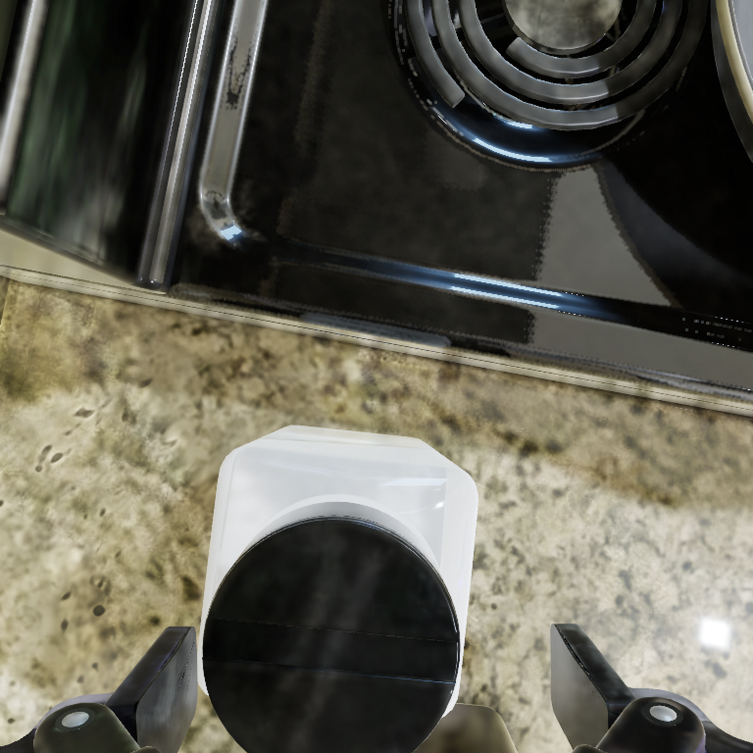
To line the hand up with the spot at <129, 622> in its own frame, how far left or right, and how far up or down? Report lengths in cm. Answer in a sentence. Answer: The alignment correction needed for the spot at <129, 622> in the tool frame is 11.9 cm left and 5.2 cm down.
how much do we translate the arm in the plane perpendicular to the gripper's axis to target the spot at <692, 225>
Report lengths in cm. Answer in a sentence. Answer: The gripper is lined up with the spot at <692, 225> once it moves 13.5 cm right and 13.2 cm up.
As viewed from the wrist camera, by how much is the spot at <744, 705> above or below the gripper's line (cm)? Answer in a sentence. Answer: In end-effector coordinates, the vertical delta from the gripper's pointing axis to the spot at <744, 705> is 9.6 cm down.
